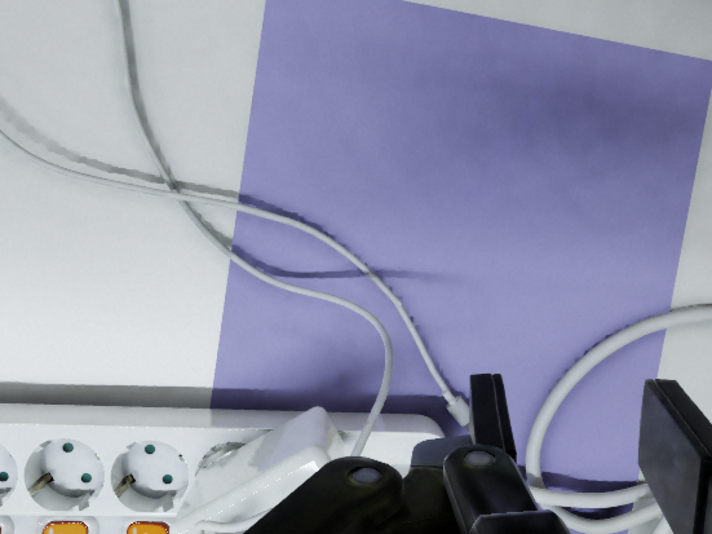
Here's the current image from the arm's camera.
Q1. Estimate depth: the thin white cable at column 456, row 402.
1: 0.095 metres
2: 0.419 metres
3: 0.045 metres
4: 0.200 metres
A1. 2: 0.419 metres

Q2. If I'm looking through this camera, how far away is pixel column 260, row 173?
1: 0.413 metres
2: 0.862 metres
A2. 1: 0.413 metres

Q3. Has pixel column 628, row 190 got more than 0.7 metres of space between it and the camera?
1: Yes
2: No
A3. 2: No

Q4. What is the distance between the thin white cable at column 456, row 402 and pixel column 260, row 173, measured point to point?
1: 0.171 metres
2: 0.352 metres
A4. 1: 0.171 metres

Q5. So how far away from us is pixel column 554, row 185 in this picture?
1: 0.864 metres
2: 1.785 metres
3: 0.418 metres
A5. 3: 0.418 metres

Q6. What distance separates pixel column 119, row 21 from the camera?
1: 0.396 metres
2: 0.204 metres
A6. 1: 0.396 metres

